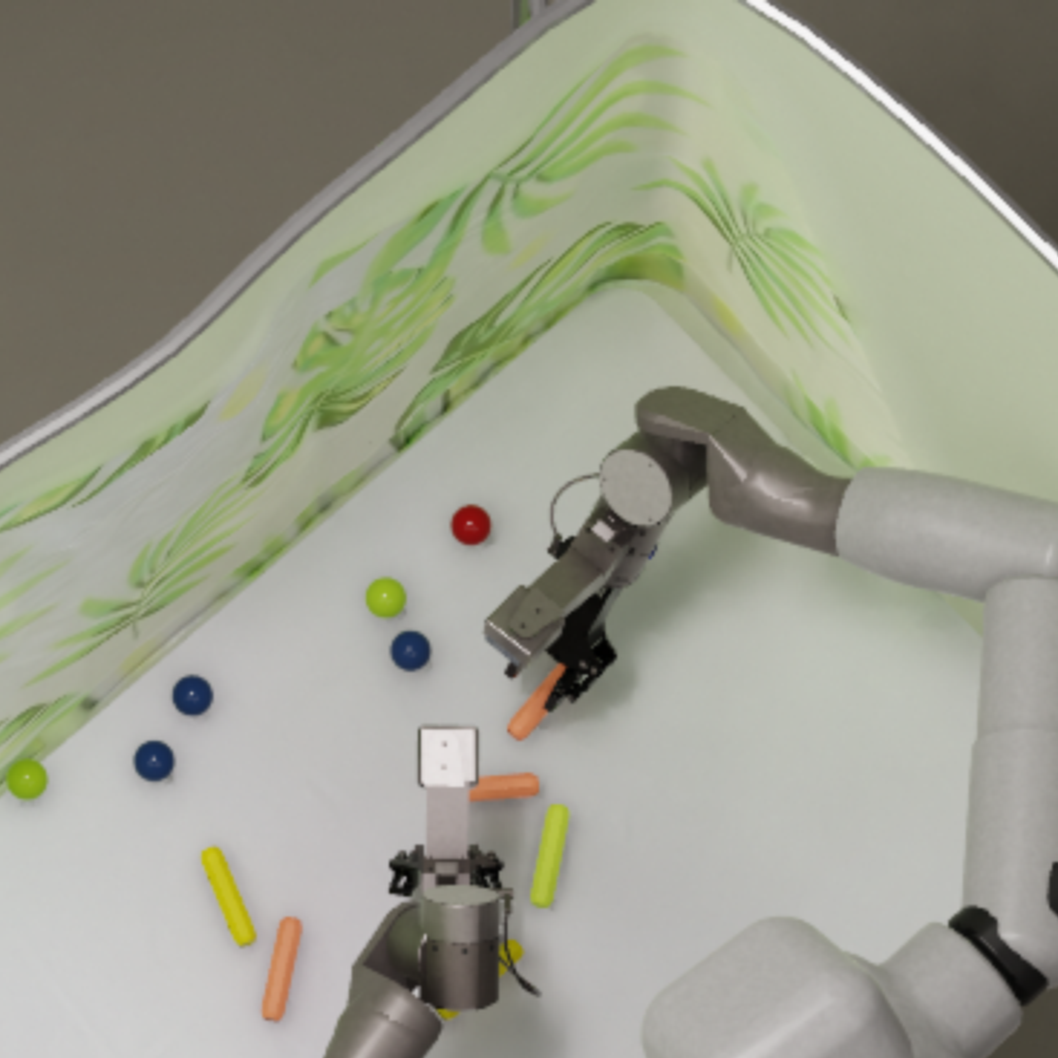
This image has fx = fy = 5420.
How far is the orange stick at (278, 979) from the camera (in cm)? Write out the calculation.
True size: about 8.5 cm
Edges: (270, 1020), (292, 917)
Apparent size = sqrt((292 - 270)^2 + (1020 - 917)^2) = 105 px
Depth = focal length * true size / apparent size = 5420 * 8.5 / 105 = 438.8 cm
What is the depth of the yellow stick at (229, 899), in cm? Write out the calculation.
True size: about 8.6 cm
Edges: (208, 848), (248, 945)
Apparent size = sqrt((248 - 208)^2 + (945 - 848)^2) = 105 px
Depth = focal length * true size / apparent size = 5420 * 8.6 / 105 = 443.9 cm
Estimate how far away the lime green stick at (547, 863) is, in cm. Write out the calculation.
True size: about 8.6 cm
Edges: (540, 907), (559, 804)
Apparent size = sqrt((559 - 540)^2 + (907 - 804)^2) = 105 px
Depth = focal length * true size / apparent size = 5420 * 8.6 / 105 = 443.9 cm
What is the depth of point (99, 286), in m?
5.279
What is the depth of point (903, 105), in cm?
378.6
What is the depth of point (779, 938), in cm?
367.1
